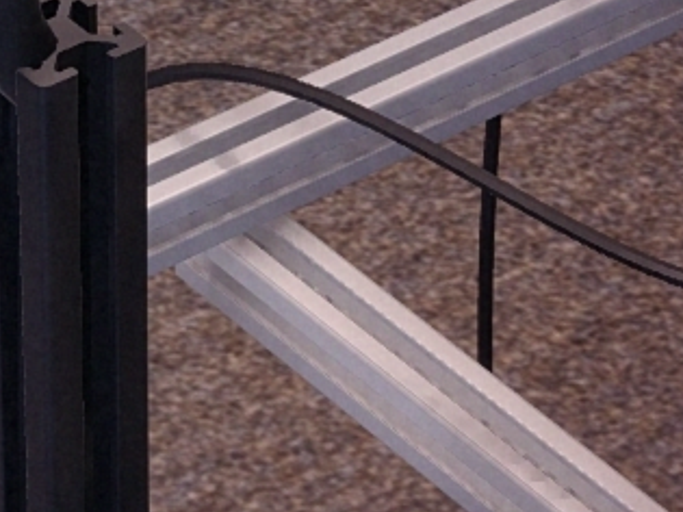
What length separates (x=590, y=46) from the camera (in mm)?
1074

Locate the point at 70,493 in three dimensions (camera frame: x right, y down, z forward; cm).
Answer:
(-4.2, 3.7, 71.2)

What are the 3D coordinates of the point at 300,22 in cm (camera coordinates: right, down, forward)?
(-1.8, -10.1, 197.6)

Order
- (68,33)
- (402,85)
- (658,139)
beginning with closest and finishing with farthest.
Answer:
1. (68,33)
2. (402,85)
3. (658,139)

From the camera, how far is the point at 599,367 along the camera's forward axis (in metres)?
1.793

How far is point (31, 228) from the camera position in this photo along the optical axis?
681 mm

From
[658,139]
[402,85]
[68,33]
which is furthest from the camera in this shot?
[658,139]

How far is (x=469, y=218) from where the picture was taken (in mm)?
1868

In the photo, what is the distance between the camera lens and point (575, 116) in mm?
1926

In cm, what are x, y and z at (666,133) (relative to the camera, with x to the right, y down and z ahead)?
(13.6, -5.1, 191.8)

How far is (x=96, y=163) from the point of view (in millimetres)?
686

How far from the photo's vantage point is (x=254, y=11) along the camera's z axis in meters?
1.982

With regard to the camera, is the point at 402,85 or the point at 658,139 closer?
the point at 402,85

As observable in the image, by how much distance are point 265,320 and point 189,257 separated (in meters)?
0.024

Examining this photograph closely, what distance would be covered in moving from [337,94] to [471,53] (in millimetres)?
33

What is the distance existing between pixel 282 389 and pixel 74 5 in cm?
110.2

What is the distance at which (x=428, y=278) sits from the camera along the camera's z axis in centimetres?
183.6

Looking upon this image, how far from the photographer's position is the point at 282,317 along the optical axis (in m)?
1.026

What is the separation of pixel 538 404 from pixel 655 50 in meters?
0.246

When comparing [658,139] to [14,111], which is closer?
[14,111]
